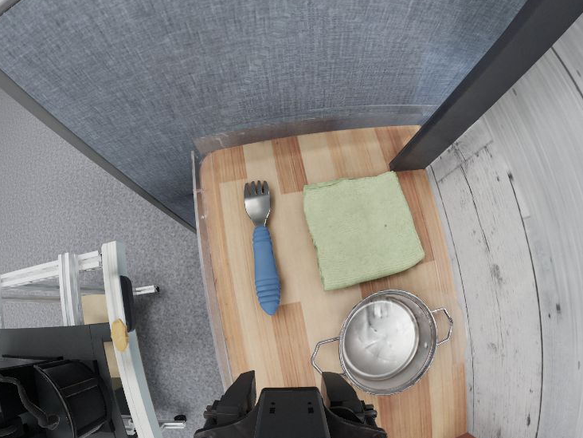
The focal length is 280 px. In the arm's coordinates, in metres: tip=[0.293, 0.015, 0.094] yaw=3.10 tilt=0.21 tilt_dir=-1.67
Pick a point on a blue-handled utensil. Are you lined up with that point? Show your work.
Blue-handled utensil: at (268, 266)
Spot straight below the gripper: (287, 362)
Error right in the picture ≈ -0.018 m
Error up in the picture ≈ 0.091 m
Picture right, in the arm's axes = (cos(yaw), sin(yaw)) = (cos(3.10), sin(3.10)) = (-0.999, 0.042)
Picture up, in the arm's axes = (-sin(yaw), cos(yaw)) = (-0.042, -0.999)
Move = error right × picture right + error up × picture up = -0.018 × (-0.999, 0.042) + 0.091 × (-0.042, -0.999) = (0.014, -0.092) m
Target = tip + move = (0.293, 0.015) + (0.014, -0.092) = (0.307, -0.077) m
Length of the move = √(0.014² + (-0.092)²) = 0.093 m
Lined up (within 0.02 m)? 0.093 ≥ 0.02, so no
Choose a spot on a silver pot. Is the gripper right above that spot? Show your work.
Silver pot: at (388, 357)
Spot straight below the gripper: (287, 362)
Error right in the picture ≈ 0.100 m
Error up in the picture ≈ -0.001 m
Picture right, in the arm's axes = (cos(yaw), sin(yaw)) = (cos(3.10), sin(3.10)) = (-0.999, 0.042)
Picture up, in the arm's axes = (-sin(yaw), cos(yaw)) = (-0.042, -0.999)
Move = error right × picture right + error up × picture up = 0.100 × (-0.999, 0.042) + (-0.001) × (-0.042, -0.999) = (-0.100, 0.005) m
Target = tip + move = (0.293, 0.015) + (-0.100, 0.005) = (0.193, 0.020) m
Length of the move = √((-0.100)² + 0.005²) = 0.100 m
Lined up (within 0.02 m)? 0.100 ≥ 0.02, so no
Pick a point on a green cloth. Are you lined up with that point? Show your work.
Green cloth: at (380, 224)
Spot straight below the gripper: (287, 362)
Error right in the picture ≈ 0.092 m
Error up in the picture ≈ 0.132 m
Picture right, in the arm's axes = (cos(yaw), sin(yaw)) = (cos(3.10), sin(3.10)) = (-0.999, 0.042)
Picture up, in the arm's axes = (-sin(yaw), cos(yaw)) = (-0.042, -0.999)
Move = error right × picture right + error up × picture up = 0.092 × (-0.999, 0.042) + 0.132 × (-0.042, -0.999) = (-0.097, -0.128) m
Target = tip + move = (0.293, 0.015) + (-0.097, -0.128) = (0.196, -0.113) m
Length of the move = √((-0.097)² + (-0.128)²) = 0.161 m
Lined up (within 0.02 m)? 0.161 ≥ 0.02, so no
